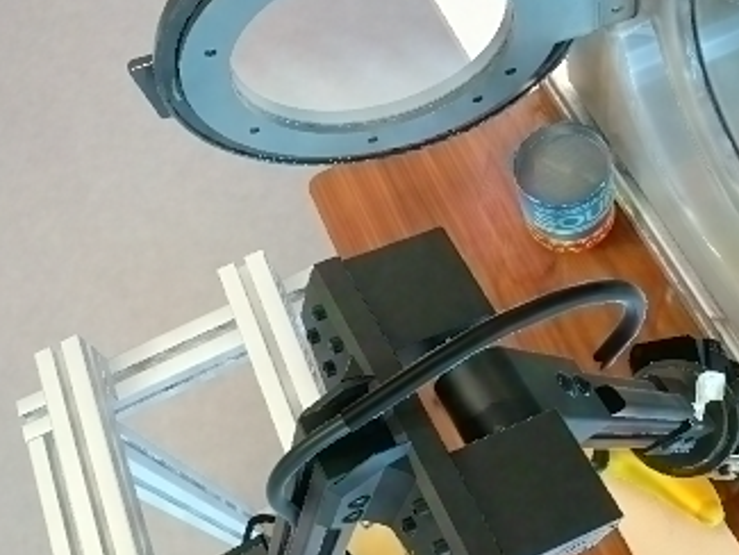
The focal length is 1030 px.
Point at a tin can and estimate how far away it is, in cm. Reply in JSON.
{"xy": [594, 210], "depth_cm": 69.0}
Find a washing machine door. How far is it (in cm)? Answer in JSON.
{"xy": [412, 44], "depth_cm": 61.3}
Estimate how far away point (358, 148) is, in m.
0.70
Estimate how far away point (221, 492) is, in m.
1.20
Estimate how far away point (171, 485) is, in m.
1.02
